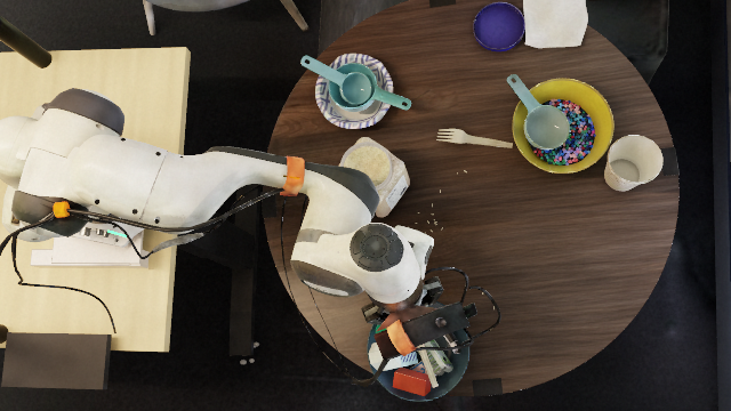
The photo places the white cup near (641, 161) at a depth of 1.42 metres.
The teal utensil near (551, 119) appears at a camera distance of 1.46 metres.
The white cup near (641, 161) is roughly 0.09 metres across.
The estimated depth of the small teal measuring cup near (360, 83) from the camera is 1.54 metres.
